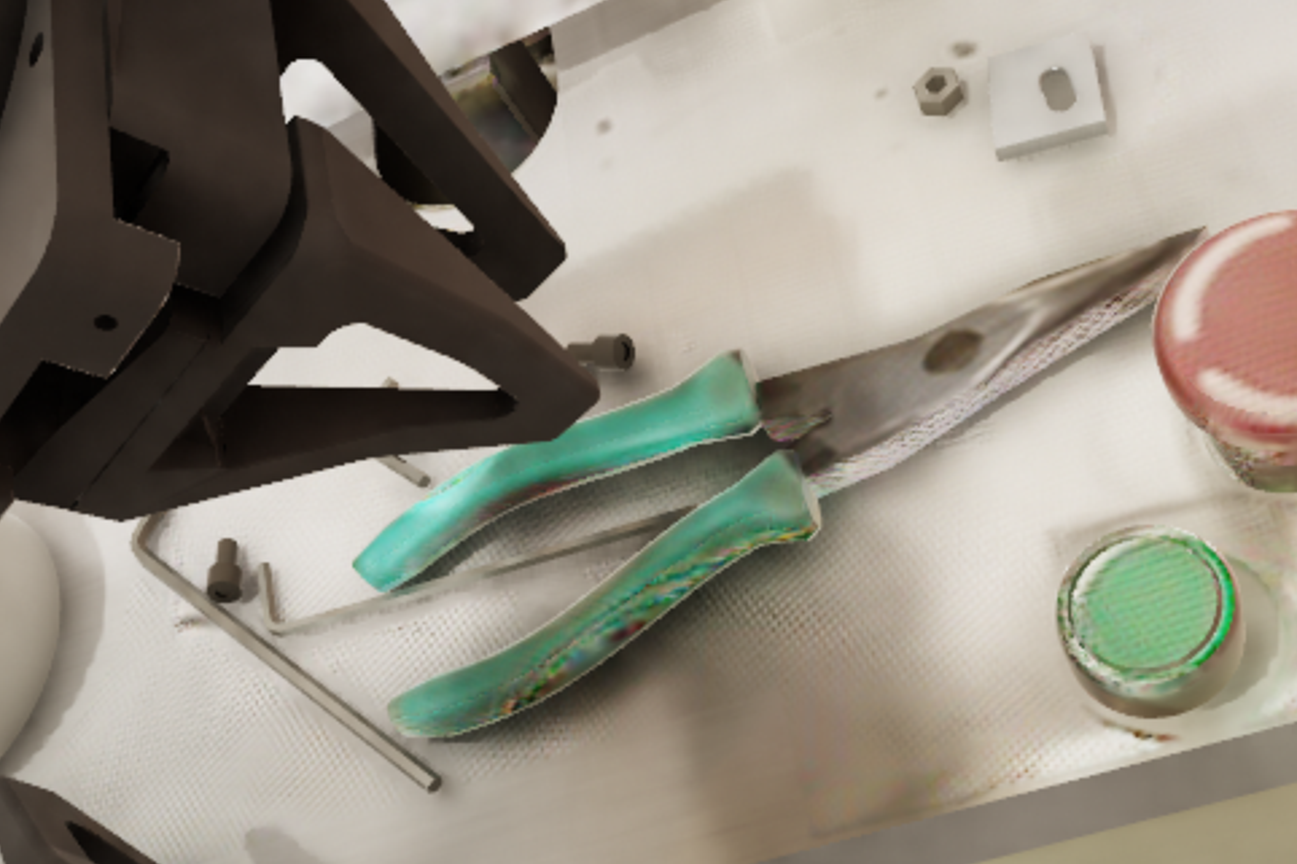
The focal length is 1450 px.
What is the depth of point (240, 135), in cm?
17.1
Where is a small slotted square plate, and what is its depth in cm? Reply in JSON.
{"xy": [1040, 103], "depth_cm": 28.6}
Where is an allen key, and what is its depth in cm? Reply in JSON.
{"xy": [275, 628], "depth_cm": 31.1}
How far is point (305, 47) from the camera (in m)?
0.213
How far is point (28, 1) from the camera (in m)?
0.167
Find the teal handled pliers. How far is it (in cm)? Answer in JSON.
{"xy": [824, 415], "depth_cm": 27.5}
